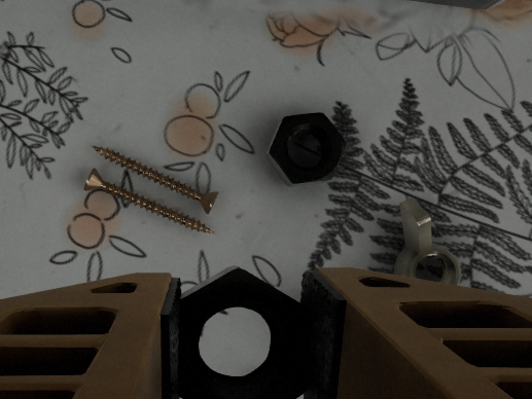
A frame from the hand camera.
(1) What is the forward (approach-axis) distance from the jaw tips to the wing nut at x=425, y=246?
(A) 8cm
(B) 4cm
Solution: (A)
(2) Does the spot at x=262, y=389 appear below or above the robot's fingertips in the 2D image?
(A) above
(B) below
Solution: (B)
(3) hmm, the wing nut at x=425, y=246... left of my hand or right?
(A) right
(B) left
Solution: (A)
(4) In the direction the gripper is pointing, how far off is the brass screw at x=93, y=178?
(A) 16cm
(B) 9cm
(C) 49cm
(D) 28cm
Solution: (B)
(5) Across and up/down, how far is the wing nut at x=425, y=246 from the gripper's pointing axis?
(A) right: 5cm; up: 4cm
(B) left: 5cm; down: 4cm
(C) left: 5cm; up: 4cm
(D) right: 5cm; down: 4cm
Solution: (D)
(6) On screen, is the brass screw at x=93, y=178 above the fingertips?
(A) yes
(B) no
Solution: (A)
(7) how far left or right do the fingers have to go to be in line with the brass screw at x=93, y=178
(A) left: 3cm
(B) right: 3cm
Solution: (A)
